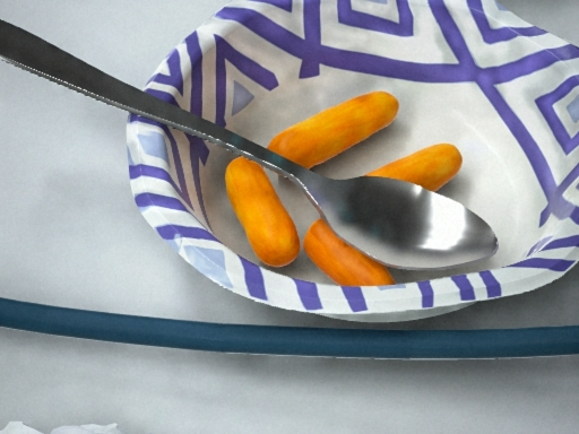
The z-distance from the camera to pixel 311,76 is 0.692 m.
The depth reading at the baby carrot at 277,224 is 0.635 m.
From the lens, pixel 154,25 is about 0.721 m away.
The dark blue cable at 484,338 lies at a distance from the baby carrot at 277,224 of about 0.080 m.
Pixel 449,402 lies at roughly 0.612 m from the camera.
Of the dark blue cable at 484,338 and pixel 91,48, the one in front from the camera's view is the dark blue cable at 484,338.
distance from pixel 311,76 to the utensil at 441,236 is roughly 0.085 m
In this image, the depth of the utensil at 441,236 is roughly 0.638 m.
